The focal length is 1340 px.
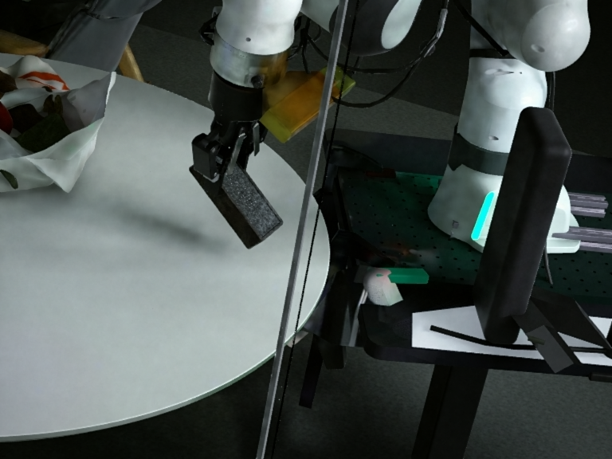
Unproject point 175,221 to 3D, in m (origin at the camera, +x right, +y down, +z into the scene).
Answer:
(-0.168, -0.011, 1.725)

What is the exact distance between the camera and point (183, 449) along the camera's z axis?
298.3 centimetres

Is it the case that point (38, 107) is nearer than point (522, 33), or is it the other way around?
point (522, 33)

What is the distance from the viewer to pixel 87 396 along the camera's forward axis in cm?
139.4

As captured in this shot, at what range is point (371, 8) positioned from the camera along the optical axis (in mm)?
1426

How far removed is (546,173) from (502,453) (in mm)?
1688

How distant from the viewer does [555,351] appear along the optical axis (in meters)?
1.662

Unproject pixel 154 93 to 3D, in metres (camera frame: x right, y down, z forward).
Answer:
(-0.231, -0.207, 2.037)

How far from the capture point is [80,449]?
115.32 inches

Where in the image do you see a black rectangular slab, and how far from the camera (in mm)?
(513,230), 1627 mm

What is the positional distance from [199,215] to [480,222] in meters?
0.405

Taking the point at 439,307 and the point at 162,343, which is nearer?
the point at 162,343

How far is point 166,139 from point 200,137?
1.257 feet

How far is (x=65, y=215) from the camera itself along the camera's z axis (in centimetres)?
169.4

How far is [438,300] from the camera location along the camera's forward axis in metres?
1.783

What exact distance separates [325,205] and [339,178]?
52 millimetres

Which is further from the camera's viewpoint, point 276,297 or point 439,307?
point 439,307

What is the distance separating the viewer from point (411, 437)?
3.147m
